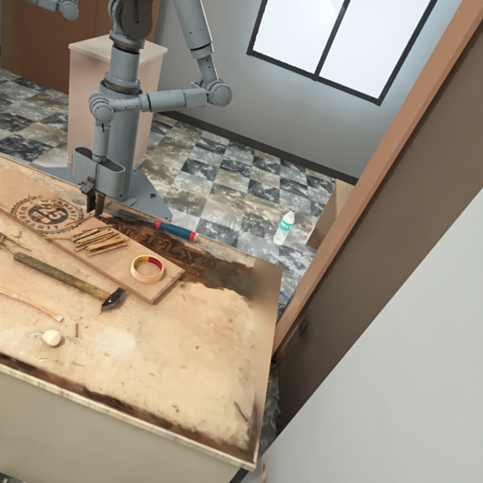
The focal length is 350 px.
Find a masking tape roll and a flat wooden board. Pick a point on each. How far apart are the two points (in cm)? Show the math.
Masking tape roll: at (138, 276), depth ≈ 94.0 cm
Flat wooden board: at (10, 184), depth ≈ 108.7 cm
Gap in the image plane ≈ 51.4 cm
Depth gap = 108.7 - 94.0 = 14.7 cm
Distance = sqrt(gap in the image plane^2 + depth gap^2) = sqrt(51.4^2 + 14.7^2) = 53.5 cm
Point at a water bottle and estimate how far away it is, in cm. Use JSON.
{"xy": [281, 231], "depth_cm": 236.2}
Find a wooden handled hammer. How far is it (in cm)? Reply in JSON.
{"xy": [61, 275], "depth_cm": 87.9}
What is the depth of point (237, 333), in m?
0.939
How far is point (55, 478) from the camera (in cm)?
96.5
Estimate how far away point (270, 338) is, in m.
0.959
